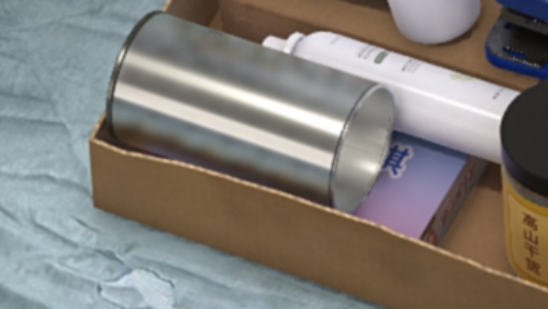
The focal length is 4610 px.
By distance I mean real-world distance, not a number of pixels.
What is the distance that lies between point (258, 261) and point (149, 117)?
0.11 metres

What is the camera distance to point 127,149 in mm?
2847

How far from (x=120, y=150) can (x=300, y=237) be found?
0.393ft

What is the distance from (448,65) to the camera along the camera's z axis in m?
2.80

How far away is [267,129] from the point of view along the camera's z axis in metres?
2.72

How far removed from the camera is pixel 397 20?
2808 millimetres

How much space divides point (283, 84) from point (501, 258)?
0.17 m

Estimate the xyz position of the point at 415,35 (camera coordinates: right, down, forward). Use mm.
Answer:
(86, -72, 2805)

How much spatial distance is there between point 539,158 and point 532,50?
4.95 inches

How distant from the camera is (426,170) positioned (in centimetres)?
278.2

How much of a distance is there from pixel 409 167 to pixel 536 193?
0.13 meters

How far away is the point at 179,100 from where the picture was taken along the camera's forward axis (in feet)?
8.99

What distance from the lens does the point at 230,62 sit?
107.86 inches

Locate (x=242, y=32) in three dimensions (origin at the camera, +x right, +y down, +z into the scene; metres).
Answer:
(-0.019, -0.076, 2.868)

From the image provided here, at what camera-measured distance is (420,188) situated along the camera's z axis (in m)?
2.77

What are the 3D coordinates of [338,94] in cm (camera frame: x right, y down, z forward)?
(3.8, -3.5, 271.7)

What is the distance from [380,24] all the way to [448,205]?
0.412 ft

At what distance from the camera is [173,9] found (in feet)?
9.34
